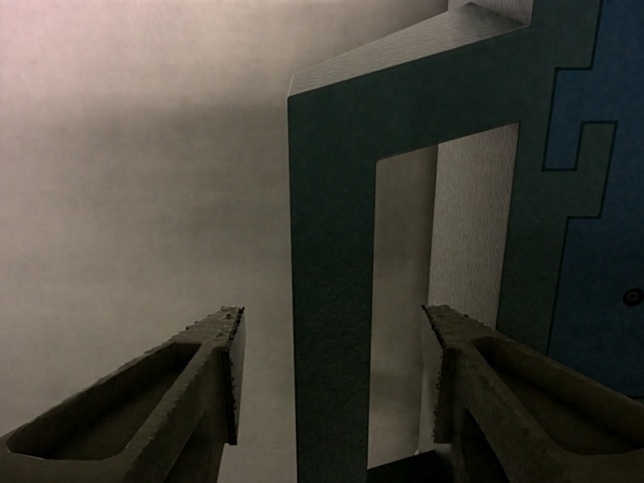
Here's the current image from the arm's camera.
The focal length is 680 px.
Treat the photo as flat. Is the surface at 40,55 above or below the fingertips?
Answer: The surface at 40,55 appears above the fingertips in the photo.
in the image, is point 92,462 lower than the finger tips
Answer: Yes.
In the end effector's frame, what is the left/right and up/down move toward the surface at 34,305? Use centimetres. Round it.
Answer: To line the gripper up with the surface at 34,305 in its own frame, it should move 9 cm to the left and 4 cm down.
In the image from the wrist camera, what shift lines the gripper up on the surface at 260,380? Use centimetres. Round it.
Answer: Needs 2 cm to the left and 7 cm down to point at the surface at 260,380.
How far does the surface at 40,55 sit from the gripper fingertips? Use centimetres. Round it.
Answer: 12 cm from the fingertips.
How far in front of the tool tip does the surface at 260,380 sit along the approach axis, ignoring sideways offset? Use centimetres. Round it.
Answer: About 7 cm along the axis.
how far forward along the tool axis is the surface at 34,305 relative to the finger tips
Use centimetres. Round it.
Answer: The surface at 34,305 is 7 cm ahead.
